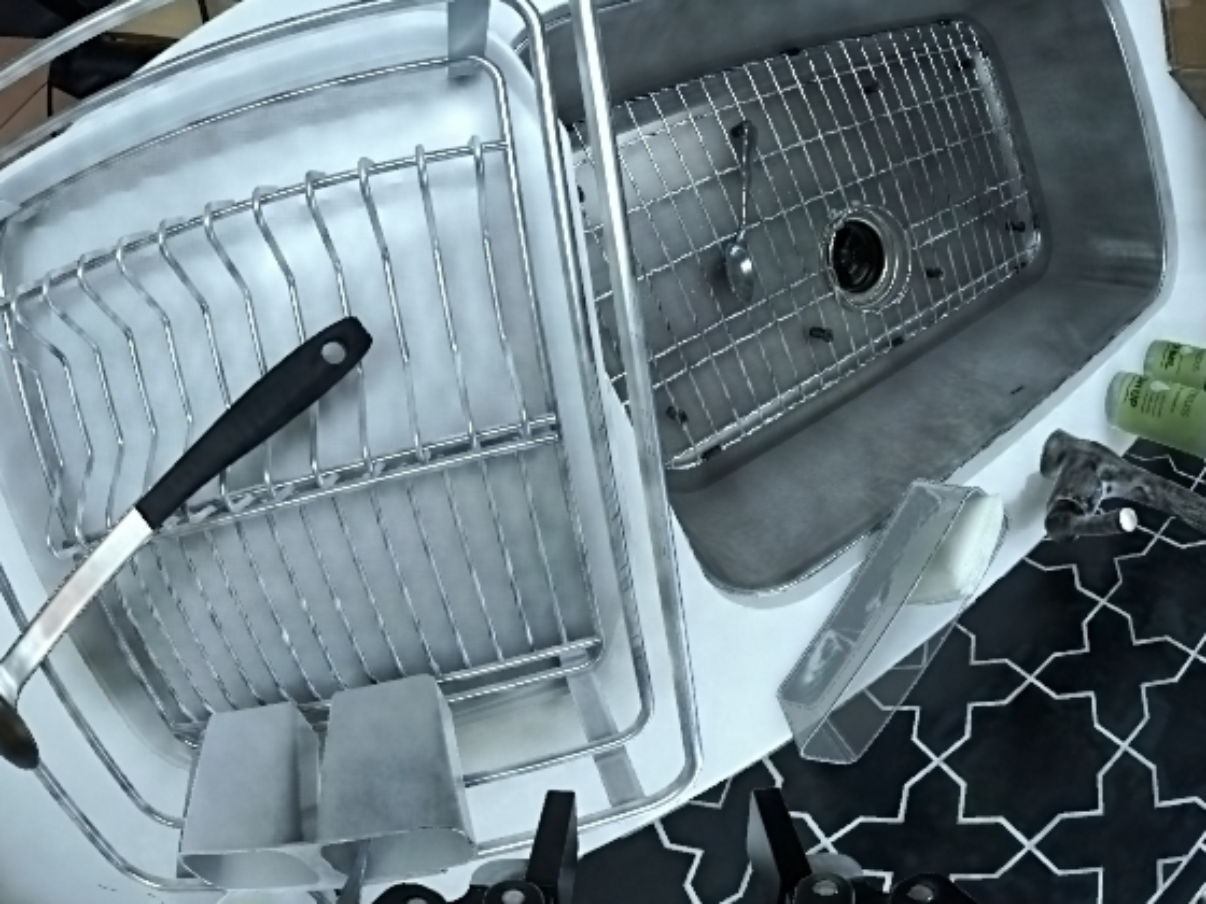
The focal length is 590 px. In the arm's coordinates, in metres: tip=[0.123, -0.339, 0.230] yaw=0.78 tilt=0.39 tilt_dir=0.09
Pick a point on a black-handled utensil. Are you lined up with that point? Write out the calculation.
Black-handled utensil: at (263, 418)
Where the gripper would land: (537, 520)
Error right in the image ~ -0.123 m
Error up in the image ~ 0.084 m
Image right, in the arm's axes = (cos(yaw), sin(yaw)) = (cos(0.78), sin(0.78)) = (0.711, 0.703)
Image up, in the arm's axes = (-sin(yaw), cos(yaw)) = (-0.703, 0.711)
Move = error right * image right + error up * image up = -0.123 * (0.711, 0.703) + 0.084 * (-0.703, 0.711) = (-0.147, -0.027) m
Goal = tip + move = (0.123, -0.339) + (-0.147, -0.027) = (-0.024, -0.366) m
Length of the move = sqrt((-0.147)**2 + (-0.027)**2) = 0.149 m
Lined up (within 0.02 m)? 0.149 >= 0.02, so no
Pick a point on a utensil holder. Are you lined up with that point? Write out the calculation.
Utensil holder: at (268, 825)
Where the gripper would land: (537, 520)
Error right in the image ~ -0.157 m
Error up in the image ~ -0.086 m
Image right, in the arm's axes = (cos(yaw), sin(yaw)) = (cos(0.78), sin(0.78)) = (0.711, 0.703)
Image up, in the arm's axes = (-sin(yaw), cos(yaw)) = (-0.703, 0.711)
Move = error right * image right + error up * image up = -0.157 * (0.711, 0.703) + (-0.086) * (-0.703, 0.711) = (-0.051, -0.172) m
Goal = tip + move = (0.123, -0.339) + (-0.051, -0.172) = (0.072, -0.511) m
Length of the move = sqrt((-0.051)**2 + (-0.172)**2) = 0.179 m
Lined up (within 0.02 m)? 0.179 >= 0.02, so no
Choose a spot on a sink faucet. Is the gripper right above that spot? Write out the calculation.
Sink faucet: at (1082, 483)
Where the gripper would land: (537, 520)
Error right in the image ~ 0.425 m
Error up in the image ~ -0.007 m (as if seen from straight overhead; perspective puts the point's pixel above the landing spot)
Image right, in the arm's axes = (cos(yaw), sin(yaw)) = (cos(0.78), sin(0.78)) = (0.711, 0.703)
Image up, in the arm's axes = (-sin(yaw), cos(yaw)) = (-0.703, 0.711)
Move = error right * image right + error up * image up = 0.425 * (0.711, 0.703) + (-0.007) * (-0.703, 0.711) = (0.307, 0.294) m
Goal = tip + move = (0.123, -0.339) + (0.307, 0.294) = (0.430, -0.045) m
Length of the move = sqrt(0.307**2 + 0.294**2) = 0.425 m
Lined up (within 0.02 m)? 0.425 >= 0.02, so no
